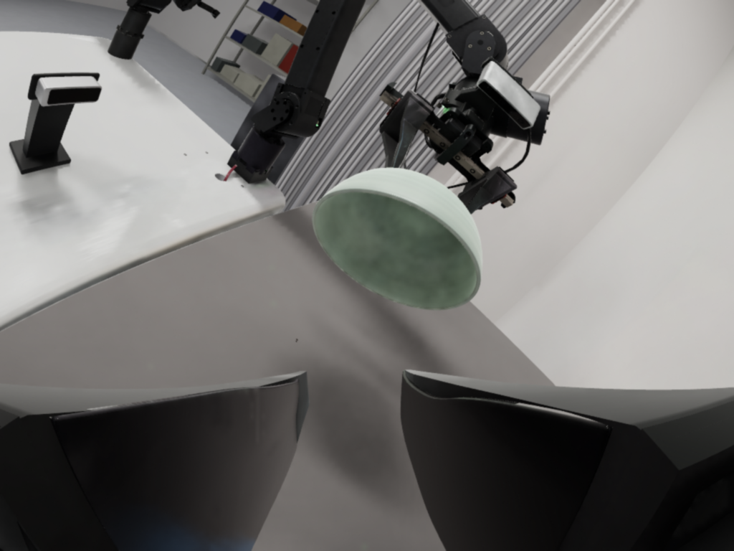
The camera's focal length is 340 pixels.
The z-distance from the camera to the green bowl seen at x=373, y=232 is 30.4 cm.
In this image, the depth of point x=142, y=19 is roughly 46.0 cm.
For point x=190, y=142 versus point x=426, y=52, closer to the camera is point x=426, y=52.
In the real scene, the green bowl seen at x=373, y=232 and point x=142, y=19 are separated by 72.0 cm, point to point.
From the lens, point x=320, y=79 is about 42.0 cm away.
